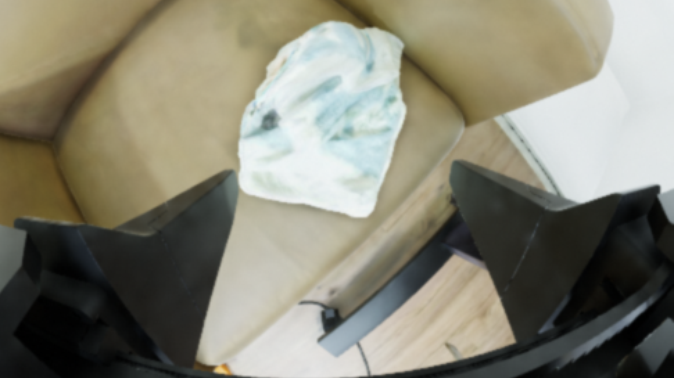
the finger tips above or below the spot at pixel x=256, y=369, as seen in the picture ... above
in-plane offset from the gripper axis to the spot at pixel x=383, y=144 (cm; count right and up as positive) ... [6.5, -7.1]
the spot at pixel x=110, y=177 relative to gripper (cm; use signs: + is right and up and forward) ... [-32.1, -12.2, 21.1]
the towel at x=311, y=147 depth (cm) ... 30.9
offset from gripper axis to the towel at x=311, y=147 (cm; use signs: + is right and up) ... [-1.7, -6.8]
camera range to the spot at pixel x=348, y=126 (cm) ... 32.4
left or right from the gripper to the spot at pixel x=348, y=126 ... right
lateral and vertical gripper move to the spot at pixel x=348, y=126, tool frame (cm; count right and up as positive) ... [2.5, -5.2]
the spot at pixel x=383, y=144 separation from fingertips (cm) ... 22.5
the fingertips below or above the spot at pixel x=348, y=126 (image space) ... below
